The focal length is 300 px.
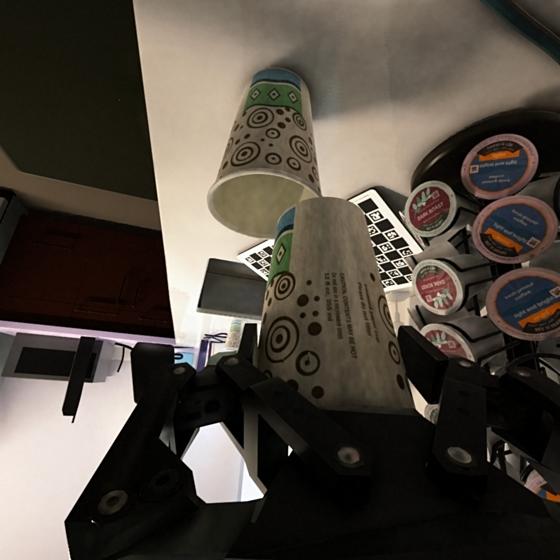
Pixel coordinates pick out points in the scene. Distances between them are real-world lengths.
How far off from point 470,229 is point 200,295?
0.934 meters

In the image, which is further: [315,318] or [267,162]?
[267,162]

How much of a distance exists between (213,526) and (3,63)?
1.732 meters

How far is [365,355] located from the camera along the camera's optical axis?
12.2 centimetres

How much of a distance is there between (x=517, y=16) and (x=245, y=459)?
0.935ft

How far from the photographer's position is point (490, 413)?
11.1 cm

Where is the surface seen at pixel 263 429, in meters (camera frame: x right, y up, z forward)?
(-0.005, -0.046, 0.091)

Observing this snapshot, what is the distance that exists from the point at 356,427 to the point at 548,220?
22.5 cm

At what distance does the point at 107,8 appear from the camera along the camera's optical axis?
94.1cm

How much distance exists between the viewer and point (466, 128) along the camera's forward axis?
271 mm

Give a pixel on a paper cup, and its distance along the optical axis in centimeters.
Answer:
[261,150], 19.2 centimeters

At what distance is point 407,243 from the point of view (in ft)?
1.357

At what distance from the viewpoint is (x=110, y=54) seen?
1077 mm

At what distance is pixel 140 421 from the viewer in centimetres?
8.1

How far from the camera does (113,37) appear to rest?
102.0cm

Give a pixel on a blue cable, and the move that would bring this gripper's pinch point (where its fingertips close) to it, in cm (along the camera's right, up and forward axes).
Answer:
[529,28], offset (13.4, 19.1, 2.0)

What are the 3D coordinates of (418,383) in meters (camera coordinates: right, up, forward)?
(0.064, -0.048, 0.137)

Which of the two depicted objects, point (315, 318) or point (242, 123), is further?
point (242, 123)

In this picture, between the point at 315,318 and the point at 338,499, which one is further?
the point at 315,318
